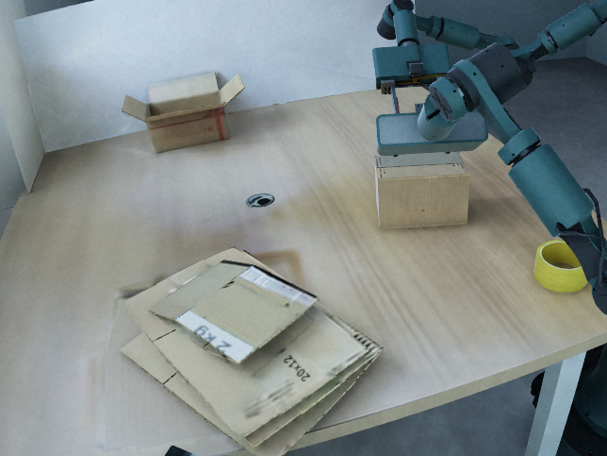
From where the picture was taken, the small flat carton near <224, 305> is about 0.77 m away.
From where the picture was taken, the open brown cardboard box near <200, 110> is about 1.43 m away.
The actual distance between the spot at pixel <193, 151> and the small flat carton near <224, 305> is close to 0.76 m.
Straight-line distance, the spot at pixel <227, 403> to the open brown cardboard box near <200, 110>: 0.94 m.
